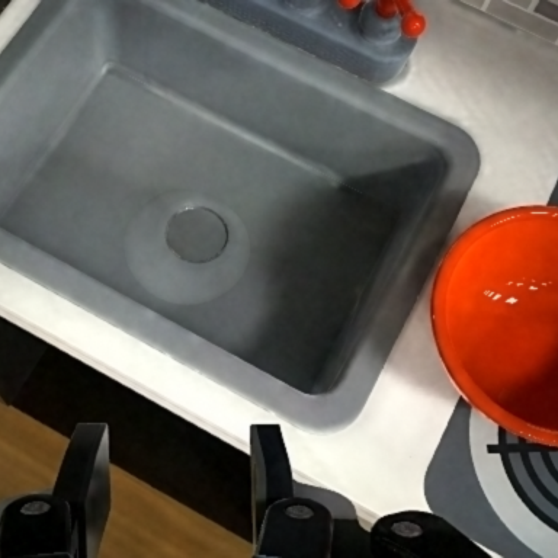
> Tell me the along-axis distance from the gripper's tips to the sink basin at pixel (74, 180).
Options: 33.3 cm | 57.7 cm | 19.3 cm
33.3 cm
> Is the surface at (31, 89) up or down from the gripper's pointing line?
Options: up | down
up
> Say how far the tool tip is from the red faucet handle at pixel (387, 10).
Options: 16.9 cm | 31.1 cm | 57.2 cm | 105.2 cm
31.1 cm
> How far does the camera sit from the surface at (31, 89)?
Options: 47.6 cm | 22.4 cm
47.6 cm
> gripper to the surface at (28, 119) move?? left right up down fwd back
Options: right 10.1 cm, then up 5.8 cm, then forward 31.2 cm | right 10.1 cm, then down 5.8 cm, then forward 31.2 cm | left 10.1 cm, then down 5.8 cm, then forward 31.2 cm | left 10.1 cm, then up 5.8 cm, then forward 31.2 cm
left 10.1 cm, then up 5.8 cm, then forward 31.2 cm
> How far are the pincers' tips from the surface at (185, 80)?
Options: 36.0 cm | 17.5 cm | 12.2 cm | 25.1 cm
36.0 cm
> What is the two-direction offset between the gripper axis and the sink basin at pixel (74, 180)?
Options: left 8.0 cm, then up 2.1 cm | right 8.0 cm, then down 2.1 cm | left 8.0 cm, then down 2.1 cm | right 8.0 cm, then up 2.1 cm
left 8.0 cm, then up 2.1 cm
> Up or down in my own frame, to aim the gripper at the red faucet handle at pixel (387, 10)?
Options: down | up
up
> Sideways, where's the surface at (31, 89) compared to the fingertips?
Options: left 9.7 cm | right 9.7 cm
left 9.7 cm
